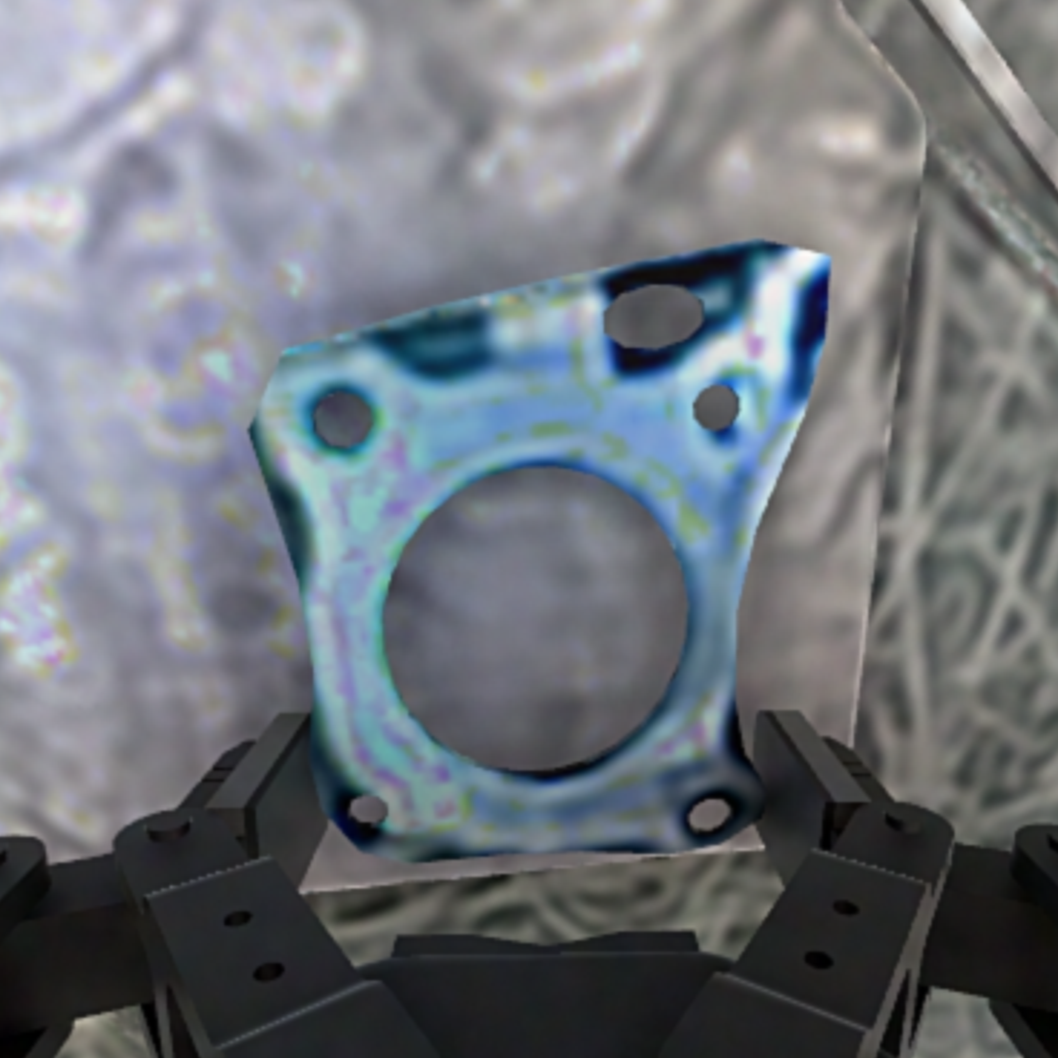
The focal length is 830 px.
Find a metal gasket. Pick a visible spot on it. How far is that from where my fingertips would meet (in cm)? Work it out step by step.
Where the fingertips would meet: pixel (542, 759), depth ≈ 15.2 cm
Metal gasket: pixel (556, 369), depth ≈ 12.2 cm
Forward = object depth − fingertip depth = 12.2 − 15.2 = -3.0 cm
Right of the fingertips ≈ 0.3 cm
Down from the fingertips ≈ -6.2 cm
Straight-line distance = √(forward² + right² + down²) = √((-3.0)² + 0.3² + (-6.2)²) = 6.9 cm
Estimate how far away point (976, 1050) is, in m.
0.21
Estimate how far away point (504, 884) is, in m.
0.20
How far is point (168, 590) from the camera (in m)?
0.15
